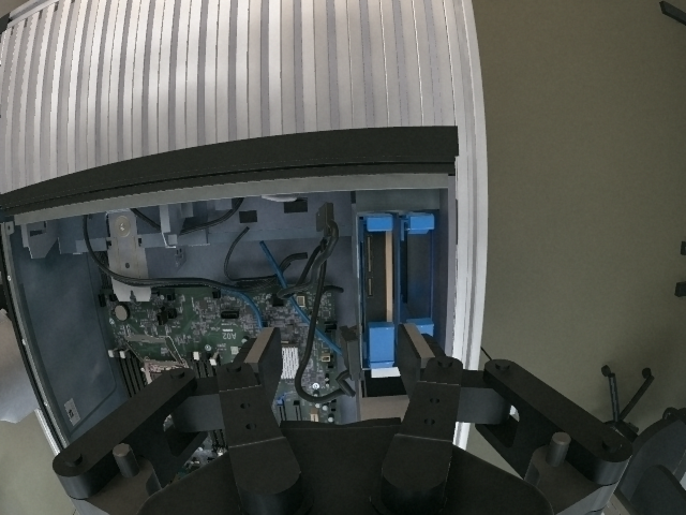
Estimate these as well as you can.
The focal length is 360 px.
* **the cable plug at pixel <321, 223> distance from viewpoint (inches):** 8
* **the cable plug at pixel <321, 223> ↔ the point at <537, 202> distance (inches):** 50
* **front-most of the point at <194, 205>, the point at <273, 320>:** point at <194, 205>
